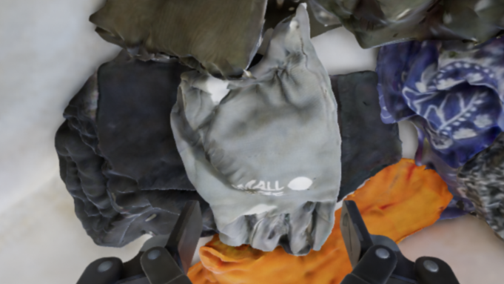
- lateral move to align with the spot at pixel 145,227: Left by 5 inches
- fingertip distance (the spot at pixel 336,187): 2 inches
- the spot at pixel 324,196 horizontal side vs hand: Right
